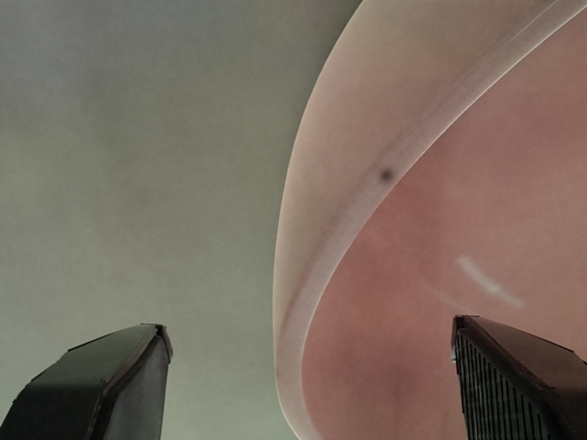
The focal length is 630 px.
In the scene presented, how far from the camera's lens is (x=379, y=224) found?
133 millimetres

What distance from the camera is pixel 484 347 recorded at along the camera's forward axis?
0.073 meters

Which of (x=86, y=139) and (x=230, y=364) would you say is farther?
(x=230, y=364)

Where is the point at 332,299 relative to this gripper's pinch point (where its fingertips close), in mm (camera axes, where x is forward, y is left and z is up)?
(33, -4, -1)

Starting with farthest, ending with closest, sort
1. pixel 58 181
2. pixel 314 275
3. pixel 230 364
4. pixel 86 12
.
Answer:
1. pixel 230 364
2. pixel 58 181
3. pixel 86 12
4. pixel 314 275

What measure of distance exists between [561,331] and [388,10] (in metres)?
0.111

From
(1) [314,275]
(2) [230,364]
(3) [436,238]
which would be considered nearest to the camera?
(1) [314,275]

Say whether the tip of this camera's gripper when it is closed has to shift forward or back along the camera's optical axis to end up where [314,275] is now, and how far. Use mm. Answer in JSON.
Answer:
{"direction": "back", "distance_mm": 21}

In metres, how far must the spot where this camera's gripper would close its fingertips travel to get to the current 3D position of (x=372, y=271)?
0.049

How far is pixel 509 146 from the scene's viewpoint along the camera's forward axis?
0.451ft

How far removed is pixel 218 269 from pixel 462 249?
2.29 inches

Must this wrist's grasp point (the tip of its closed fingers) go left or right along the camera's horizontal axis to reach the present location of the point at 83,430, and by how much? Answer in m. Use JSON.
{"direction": "left", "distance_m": 0.020}

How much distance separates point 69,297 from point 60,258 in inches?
0.54

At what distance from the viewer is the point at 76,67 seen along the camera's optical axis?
0.343ft

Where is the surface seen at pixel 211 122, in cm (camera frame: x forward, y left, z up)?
(11.9, 1.5, 1.8)

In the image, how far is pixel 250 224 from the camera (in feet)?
0.468

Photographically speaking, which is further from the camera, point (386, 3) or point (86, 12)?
point (86, 12)

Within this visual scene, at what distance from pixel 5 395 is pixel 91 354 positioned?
121 mm

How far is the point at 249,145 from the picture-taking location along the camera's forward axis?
126 mm

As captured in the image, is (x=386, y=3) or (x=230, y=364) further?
(x=230, y=364)

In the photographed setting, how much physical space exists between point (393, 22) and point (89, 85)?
0.204 feet

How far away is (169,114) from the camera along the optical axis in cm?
11.6

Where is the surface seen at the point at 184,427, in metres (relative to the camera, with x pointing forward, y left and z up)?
(0.207, 0.036, -0.068)

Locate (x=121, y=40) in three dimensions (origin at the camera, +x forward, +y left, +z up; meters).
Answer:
(0.103, 0.028, 0.029)

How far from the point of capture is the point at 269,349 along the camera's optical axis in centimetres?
18.4

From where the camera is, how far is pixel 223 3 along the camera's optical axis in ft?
0.336
